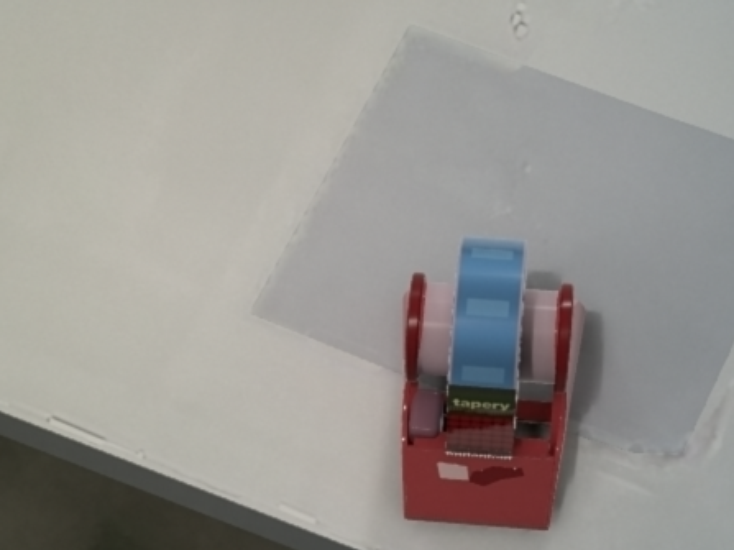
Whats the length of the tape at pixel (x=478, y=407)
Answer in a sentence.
Taking its longest dimension, the tape at pixel (x=478, y=407) measures about 11.5 cm.
